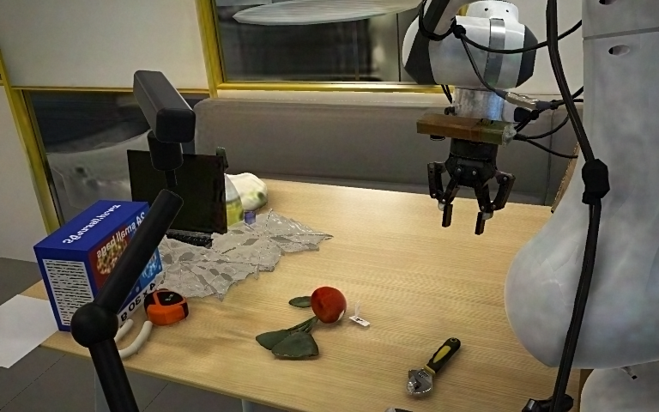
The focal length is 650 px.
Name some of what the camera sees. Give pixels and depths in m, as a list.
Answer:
- plastic wrap (274, 230): 1.662 m
- tape measure (172, 306): 1.347 m
- white bent tube (144, 331): 1.303 m
- adjustable wrench (416, 378): 1.118 m
- plush radish (281, 342): 1.246 m

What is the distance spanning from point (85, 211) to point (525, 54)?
98.6 centimetres

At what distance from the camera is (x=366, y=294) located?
55.07 inches

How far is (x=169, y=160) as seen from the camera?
631 millimetres

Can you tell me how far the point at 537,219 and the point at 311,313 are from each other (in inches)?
26.49

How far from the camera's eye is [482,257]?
1507 mm

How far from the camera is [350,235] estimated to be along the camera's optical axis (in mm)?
1659

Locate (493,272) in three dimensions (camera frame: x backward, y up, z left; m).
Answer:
(-1.441, -0.147, -0.362)

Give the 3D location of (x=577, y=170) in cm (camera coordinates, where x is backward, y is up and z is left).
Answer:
(-49.8, 2.7, -18.9)

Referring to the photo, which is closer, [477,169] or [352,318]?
[477,169]

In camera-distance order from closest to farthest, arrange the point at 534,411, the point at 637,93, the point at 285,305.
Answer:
the point at 637,93
the point at 534,411
the point at 285,305

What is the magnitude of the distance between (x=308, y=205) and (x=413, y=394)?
0.846 metres

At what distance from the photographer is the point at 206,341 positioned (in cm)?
129.0

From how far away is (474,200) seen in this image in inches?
70.65

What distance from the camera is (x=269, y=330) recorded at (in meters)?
1.308

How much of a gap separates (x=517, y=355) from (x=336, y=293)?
36.0cm

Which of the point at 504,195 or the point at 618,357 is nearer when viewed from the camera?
the point at 618,357

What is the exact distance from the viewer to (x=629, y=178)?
1.487 ft
